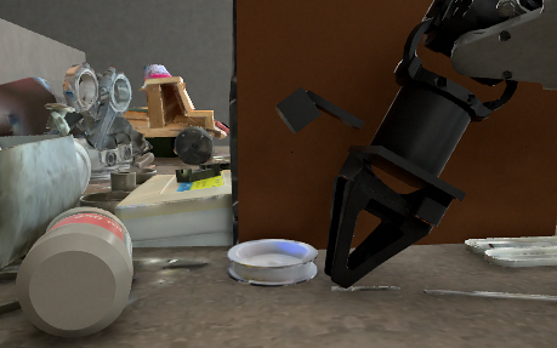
How much distance separates the camera from the white spool near (x=270, y=254)?

40.7 centimetres.

What's the z-distance of the long thin metal rod near (x=536, y=296) from the camera?

31.7 centimetres.

If you measured straight from point (x=535, y=172) to the white spool near (x=270, y=254) with a ruler, what would you get?

29.9 centimetres.

What's the depth of the plastic bottle near (x=72, y=290) in this frame?

25.2 centimetres.

Distance of point (x=431, y=170) from the lens?

31.2 centimetres.

Give me the range from the camera to point (x=431, y=308).

30.6 centimetres.

Is it point (x=336, y=347) or point (x=535, y=172) that's farther from the camera?

Point (x=535, y=172).

